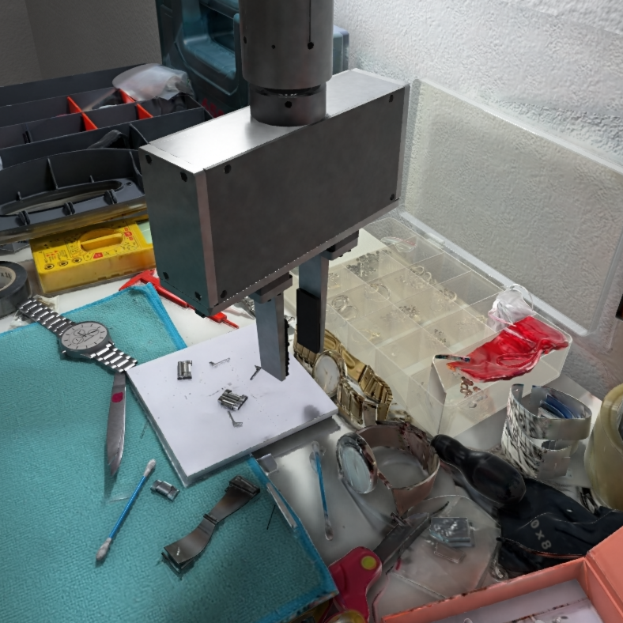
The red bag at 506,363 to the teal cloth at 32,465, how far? 337 mm
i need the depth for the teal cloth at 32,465 465 mm
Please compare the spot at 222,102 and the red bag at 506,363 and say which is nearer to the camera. the red bag at 506,363
